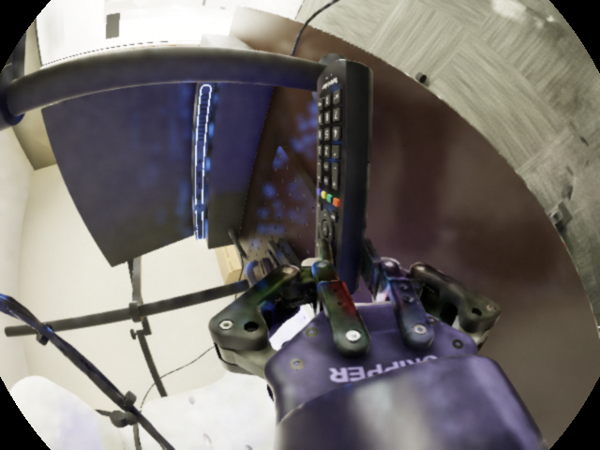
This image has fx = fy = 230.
The actual distance between the remote control near [342, 123] and the surface at [232, 159] is close to 12.5 inches.
The actual distance between the surface at [353, 339] and the surface at [397, 289] is close to 1.5 inches.
The actual distance between the surface at [334, 70] and the surface at [85, 160] is close to 14.3 inches.
The actual distance between the surface at [237, 100] and the surface at [374, 221] is close to 10.5 inches.
Looking at the remote control near [342, 123] and the surface at [397, 289], the one further back is the remote control near [342, 123].
Comparing the surface at [232, 159] with the surface at [374, 221], the nearer to the camera is the surface at [374, 221].
From where the picture was taken, the surface at [353, 339] is about 2.7 inches away.
Comparing the surface at [334, 70] and the surface at [237, 100], the smaller distance from the camera belongs to the surface at [334, 70].
